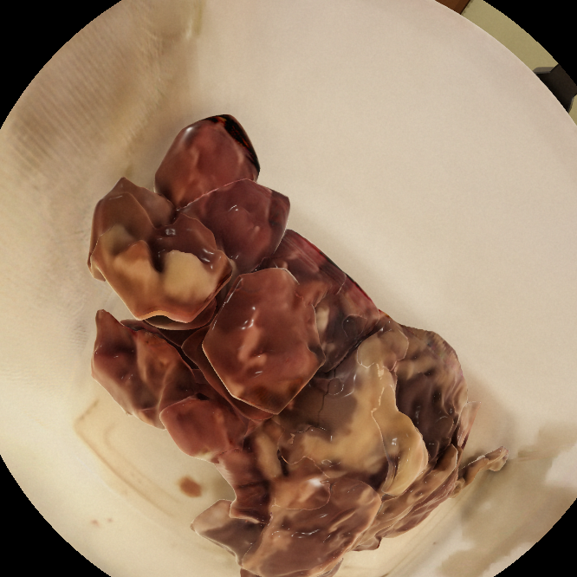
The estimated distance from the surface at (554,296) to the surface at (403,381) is 0.093 m.
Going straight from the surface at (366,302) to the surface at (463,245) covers 0.059 m.
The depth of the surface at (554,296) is 0.056 m.
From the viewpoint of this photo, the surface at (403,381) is 0.114 m away.
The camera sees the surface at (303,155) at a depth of 0.110 m.
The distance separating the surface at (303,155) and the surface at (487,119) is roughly 0.089 m.
